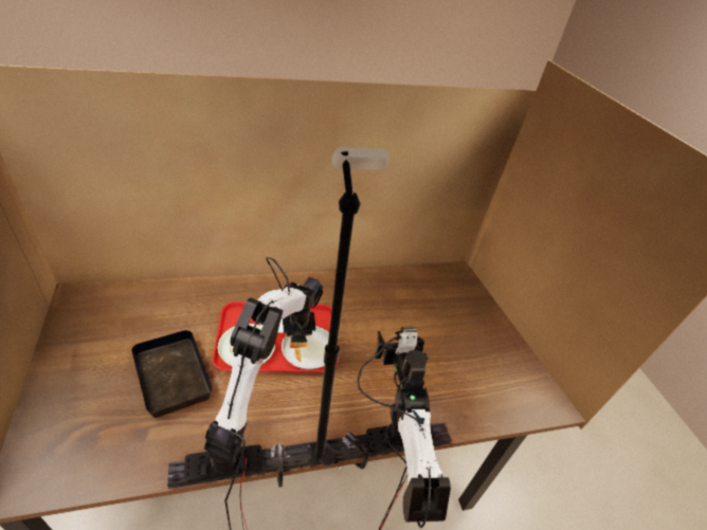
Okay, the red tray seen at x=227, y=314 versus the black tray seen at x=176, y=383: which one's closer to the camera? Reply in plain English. Looks like the black tray.
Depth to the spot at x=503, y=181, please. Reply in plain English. Roughly 177 centimetres.
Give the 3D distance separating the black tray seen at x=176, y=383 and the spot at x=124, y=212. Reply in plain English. Approximately 59 centimetres.
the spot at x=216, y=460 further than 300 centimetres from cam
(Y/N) N
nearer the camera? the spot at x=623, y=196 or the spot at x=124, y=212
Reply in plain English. I'd say the spot at x=623, y=196.
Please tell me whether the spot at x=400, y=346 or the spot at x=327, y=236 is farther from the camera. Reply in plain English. The spot at x=327, y=236 sits farther back.
